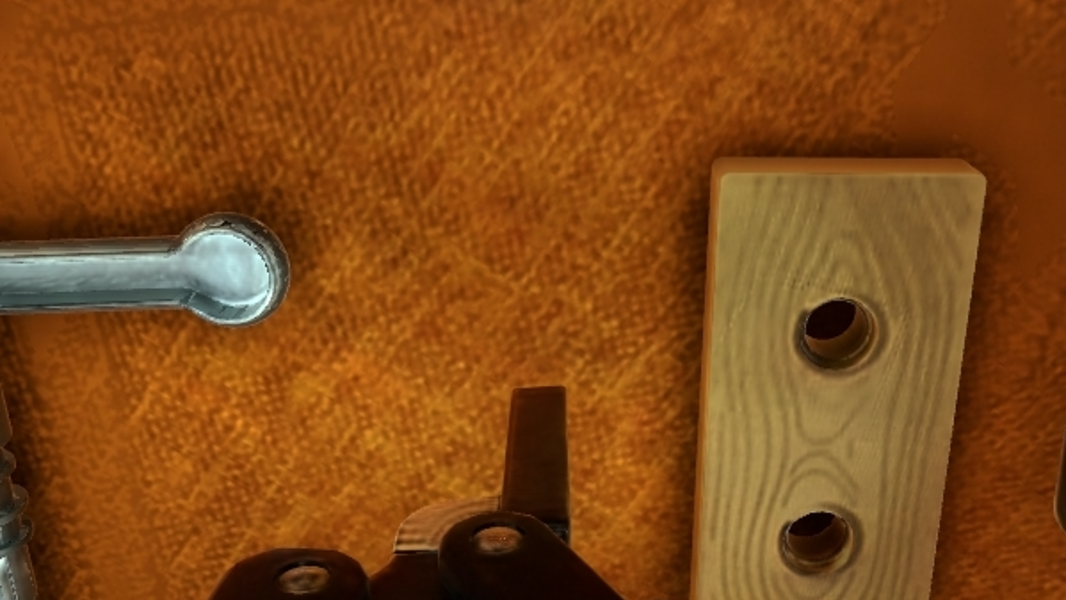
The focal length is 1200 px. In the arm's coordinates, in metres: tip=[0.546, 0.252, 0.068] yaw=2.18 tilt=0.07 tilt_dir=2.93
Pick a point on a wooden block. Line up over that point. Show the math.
Wooden block: at (896, 232)
Going straight down, the gripper lands at: (773, 386)
Gap right in the image ≈ 0.017 m
Gap up in the image ≈ 0.025 m
Image right, in the arm's axes = (cos(yaw), sin(yaw)) = (cos(2.18), sin(2.18)) = (-0.572, 0.820)
Image up, in the arm's axes = (-sin(yaw), cos(yaw)) = (-0.820, -0.572)
Move = gap right × image right + gap up × image up = 0.017 × (-0.572, 0.820) + 0.025 × (-0.820, -0.572) = (-0.030, 0.000) m
New position = tip + move = (0.546, 0.252) + (-0.030, 0.000) = (0.516, 0.252) m
Length of the move = √((-0.030)² + 0.000²) = 0.030 m
Already lined up (within 0.02 m)? 0.030 ≥ 0.02, so no
